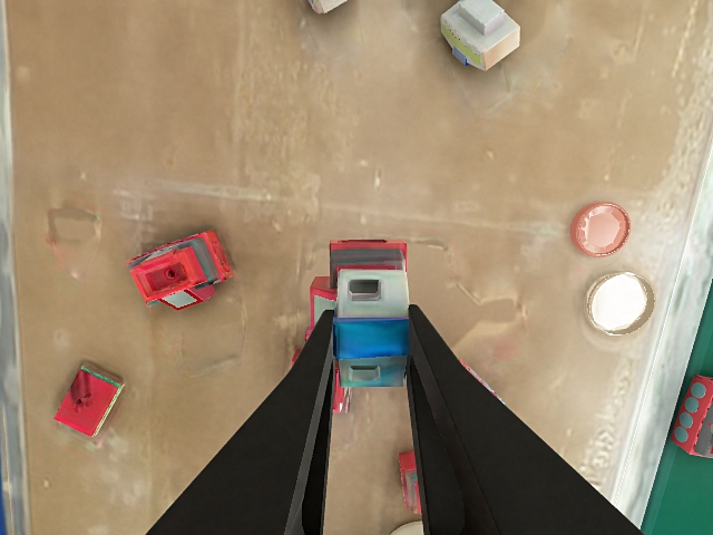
The distance separating the pink cap seen at column 588, row 236 and the red block seen at column 193, row 261 is roughly 8.7 in.
The z-distance from the camera to the red block seen at column 193, row 261 is 7.8 in.
The estimated depth of the round cap seen at column 616, row 298 from the camera is 9.0 in.
Of the spot at column 565, row 18 and the spot at column 654, row 331, the one farther from the camera is the spot at column 654, row 331.
In the real scene, the round cap seen at column 616, row 298 and the spot at column 674, row 274 are separated by 1.5 in, point to point.
Seen from the camera, the spot at column 391, row 449 lies at a depth of 9.8 in.
In camera coordinates, the pink cap seen at column 588, row 236 has a depth of 8.6 in.
The distance from the camera to the spot at column 674, row 274 is 9.0 in.
